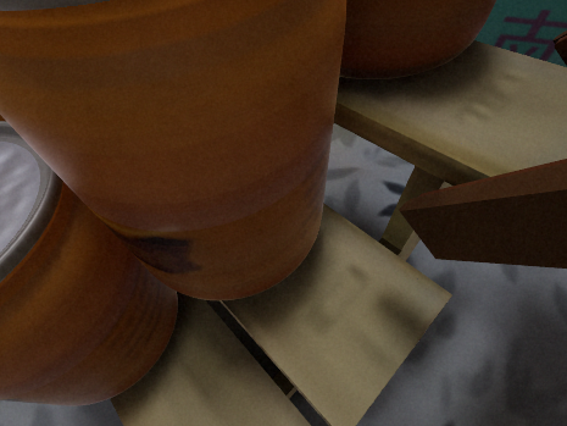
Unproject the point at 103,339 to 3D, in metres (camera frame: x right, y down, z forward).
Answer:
(-0.052, 0.036, 0.084)

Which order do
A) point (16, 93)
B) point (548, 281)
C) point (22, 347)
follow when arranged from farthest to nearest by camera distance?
1. point (548, 281)
2. point (22, 347)
3. point (16, 93)

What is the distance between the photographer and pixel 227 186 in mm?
50

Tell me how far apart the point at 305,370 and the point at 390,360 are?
23 mm

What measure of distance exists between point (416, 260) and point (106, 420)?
0.629 feet

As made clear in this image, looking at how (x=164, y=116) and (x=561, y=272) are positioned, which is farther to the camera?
(x=561, y=272)

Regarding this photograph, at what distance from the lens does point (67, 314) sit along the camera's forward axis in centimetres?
7.0

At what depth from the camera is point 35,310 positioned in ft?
0.205

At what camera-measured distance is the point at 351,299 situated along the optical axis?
96mm

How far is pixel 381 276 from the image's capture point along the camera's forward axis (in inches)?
3.95

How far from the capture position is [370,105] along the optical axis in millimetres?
85

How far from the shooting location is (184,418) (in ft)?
0.370

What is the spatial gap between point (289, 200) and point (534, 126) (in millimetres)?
63

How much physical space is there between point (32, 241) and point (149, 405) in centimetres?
8.9

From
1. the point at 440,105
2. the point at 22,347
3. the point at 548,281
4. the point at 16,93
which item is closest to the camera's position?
the point at 16,93

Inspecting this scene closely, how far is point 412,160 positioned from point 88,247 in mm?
84

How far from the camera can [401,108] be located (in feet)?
0.276

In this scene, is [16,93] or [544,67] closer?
[16,93]

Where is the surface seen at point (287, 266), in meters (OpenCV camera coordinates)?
(0.001, 0.015, 0.087)

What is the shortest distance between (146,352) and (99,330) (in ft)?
0.107

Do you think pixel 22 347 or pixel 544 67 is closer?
pixel 22 347

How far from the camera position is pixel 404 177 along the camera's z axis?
232mm

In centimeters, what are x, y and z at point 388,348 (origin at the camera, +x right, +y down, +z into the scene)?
(2.9, 3.8, 8.8)
